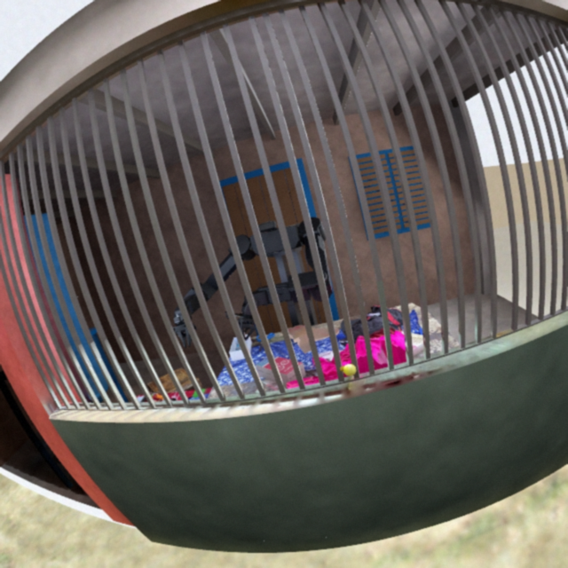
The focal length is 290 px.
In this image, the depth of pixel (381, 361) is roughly 908 mm.
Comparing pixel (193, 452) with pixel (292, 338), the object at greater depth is pixel (292, 338).
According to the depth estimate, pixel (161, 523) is 1095 mm from the camera.
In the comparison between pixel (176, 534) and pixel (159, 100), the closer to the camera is pixel (176, 534).
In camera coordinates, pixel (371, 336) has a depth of 1104 mm.
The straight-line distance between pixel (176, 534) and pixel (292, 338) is 1361 mm.
